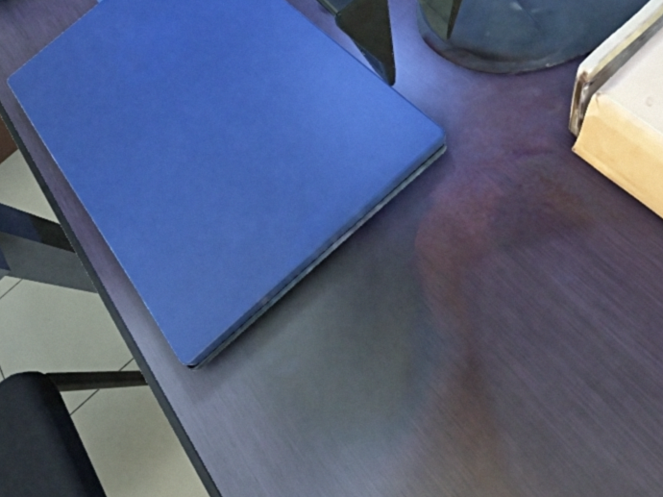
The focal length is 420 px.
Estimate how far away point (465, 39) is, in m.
0.31
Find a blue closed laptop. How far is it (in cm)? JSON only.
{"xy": [303, 151], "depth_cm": 30.0}
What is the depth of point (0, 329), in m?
1.25
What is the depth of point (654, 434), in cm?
22.3
